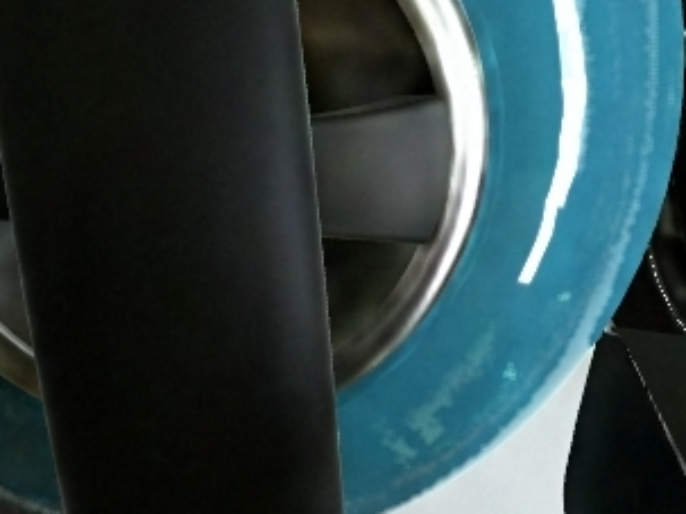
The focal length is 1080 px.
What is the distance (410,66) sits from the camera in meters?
0.164

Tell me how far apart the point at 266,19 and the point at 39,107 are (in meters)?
0.020

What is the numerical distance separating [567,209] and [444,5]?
0.139 feet

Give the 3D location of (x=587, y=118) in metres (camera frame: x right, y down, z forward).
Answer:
(0.039, -0.022, 0.179)

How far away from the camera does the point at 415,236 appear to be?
167 mm

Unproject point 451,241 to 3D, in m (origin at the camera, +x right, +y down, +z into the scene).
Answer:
(0.017, -0.002, 0.170)

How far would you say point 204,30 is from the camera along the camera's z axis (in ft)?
0.283

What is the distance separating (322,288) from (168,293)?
0.047ft

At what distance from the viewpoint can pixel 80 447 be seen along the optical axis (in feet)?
0.306

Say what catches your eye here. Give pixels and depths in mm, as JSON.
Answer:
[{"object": "blue kettle", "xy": [96, 60], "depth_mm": 85}]

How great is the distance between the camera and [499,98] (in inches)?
6.66

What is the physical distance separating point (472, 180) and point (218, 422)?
0.086 meters

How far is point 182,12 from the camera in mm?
86

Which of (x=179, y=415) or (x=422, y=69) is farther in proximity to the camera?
(x=422, y=69)

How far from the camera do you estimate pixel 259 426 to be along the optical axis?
0.093 metres

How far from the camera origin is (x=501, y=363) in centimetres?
19.1

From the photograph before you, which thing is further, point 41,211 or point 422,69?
point 422,69
